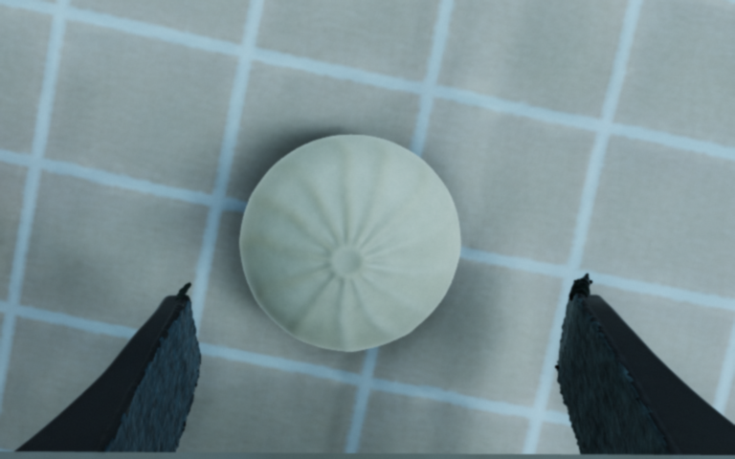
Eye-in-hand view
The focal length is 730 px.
- the white bun at x=335, y=277 z-depth (millimetres): 150
- the spot at x=73, y=180 distance from viewpoint (millimetres): 187
- camera-to-spot at x=305, y=319 distance (millimetres): 158
